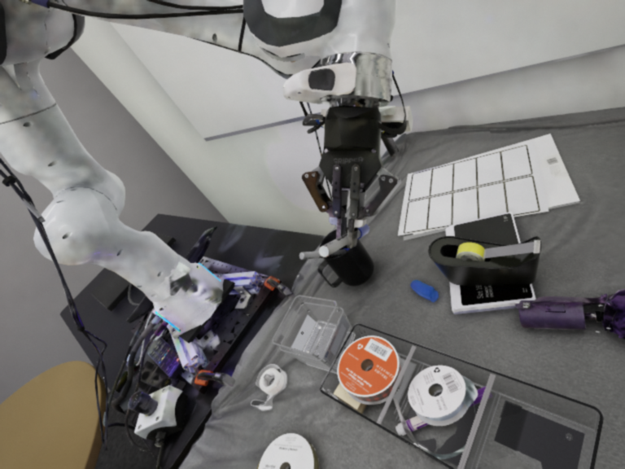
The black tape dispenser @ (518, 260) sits 51.3 cm from the camera.
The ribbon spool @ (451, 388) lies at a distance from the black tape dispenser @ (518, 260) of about 21.0 cm.
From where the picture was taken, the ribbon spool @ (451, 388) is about 47.0 cm away.
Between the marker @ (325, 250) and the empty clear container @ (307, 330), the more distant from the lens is the empty clear container.
